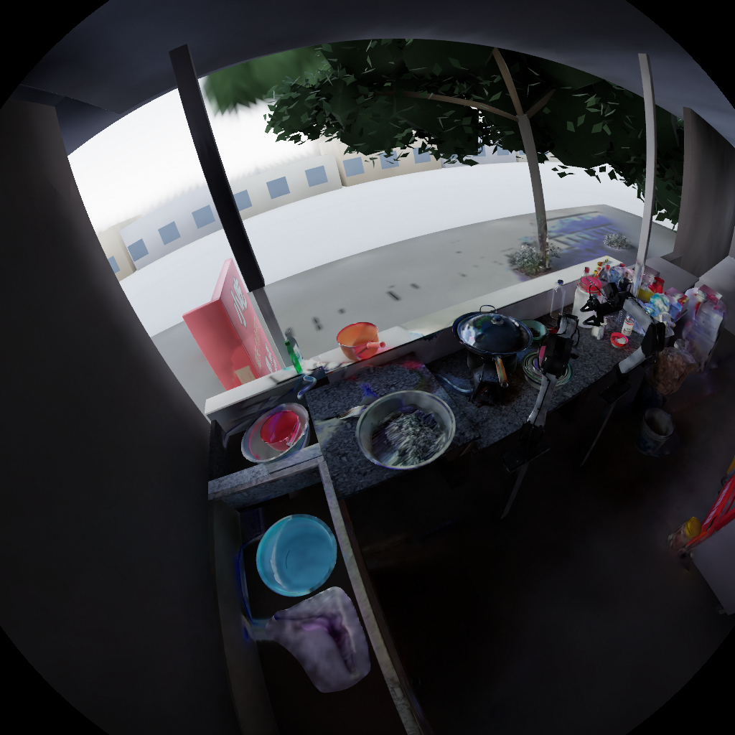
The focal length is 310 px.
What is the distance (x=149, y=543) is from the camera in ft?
2.019

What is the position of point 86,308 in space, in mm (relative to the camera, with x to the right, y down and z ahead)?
(-877, -185, 672)

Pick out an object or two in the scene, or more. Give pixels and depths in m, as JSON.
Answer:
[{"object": "dark domed wok lid", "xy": [497, 329], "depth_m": 1.279}, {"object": "orange plastic ladle", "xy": [360, 339], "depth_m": 1.558}, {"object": "blue plastic basin", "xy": [281, 562], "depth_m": 1.028}, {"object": "red water scoop", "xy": [282, 435], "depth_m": 1.428}, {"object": "purple bag", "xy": [330, 666], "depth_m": 0.583}, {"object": "large steel basin", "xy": [413, 396], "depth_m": 1.185}]

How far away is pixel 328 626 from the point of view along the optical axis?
0.691 m

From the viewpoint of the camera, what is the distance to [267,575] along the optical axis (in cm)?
93.1

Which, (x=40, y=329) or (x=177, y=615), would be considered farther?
(x=177, y=615)

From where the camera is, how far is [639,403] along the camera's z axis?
1.618 m

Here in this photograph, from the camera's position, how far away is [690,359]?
1.214 m

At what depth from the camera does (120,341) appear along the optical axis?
839 millimetres

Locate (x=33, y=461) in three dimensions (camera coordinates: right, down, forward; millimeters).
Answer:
(-687, 194, 344)

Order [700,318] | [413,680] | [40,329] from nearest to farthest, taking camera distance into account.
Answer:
[40,329], [413,680], [700,318]

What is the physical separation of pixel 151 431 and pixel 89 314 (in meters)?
0.450

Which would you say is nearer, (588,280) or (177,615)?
(177,615)

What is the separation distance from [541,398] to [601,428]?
76.2 centimetres

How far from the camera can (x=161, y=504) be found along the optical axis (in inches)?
30.10

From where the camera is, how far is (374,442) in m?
1.118

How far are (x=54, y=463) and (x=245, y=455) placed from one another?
2.842 feet

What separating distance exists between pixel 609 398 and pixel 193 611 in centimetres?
180.2
